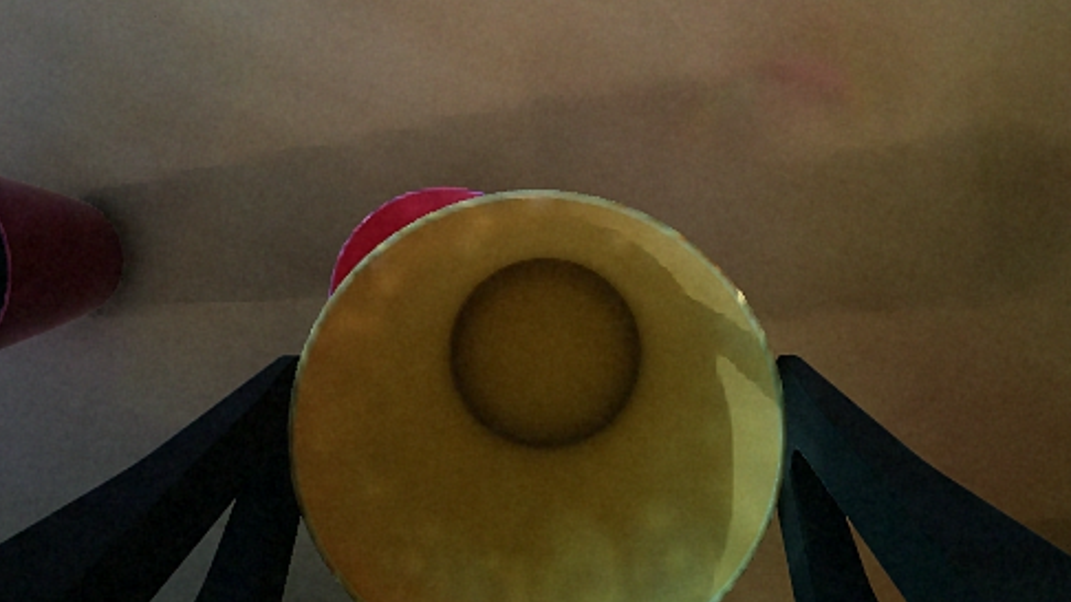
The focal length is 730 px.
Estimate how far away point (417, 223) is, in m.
0.11
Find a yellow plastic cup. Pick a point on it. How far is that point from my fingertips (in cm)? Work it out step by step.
Where the fingertips would meet: at (540, 382), depth ≈ 12.0 cm
Yellow plastic cup: at (556, 382), depth ≈ 19.3 cm
Forward = object depth - fingertip depth = 19.3 - 12.0 = 7.3 cm
Right of the fingertips ≈ 0.2 cm
Down from the fingertips ≈ 0.9 cm
Straight-line distance = √(forward² + right² + down²) = √(7.3² + 0.2² + 0.9²) = 7.4 cm
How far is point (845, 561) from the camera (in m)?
0.10
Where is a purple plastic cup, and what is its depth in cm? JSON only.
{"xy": [58, 250], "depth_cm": 26.5}
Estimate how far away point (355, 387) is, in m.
0.13
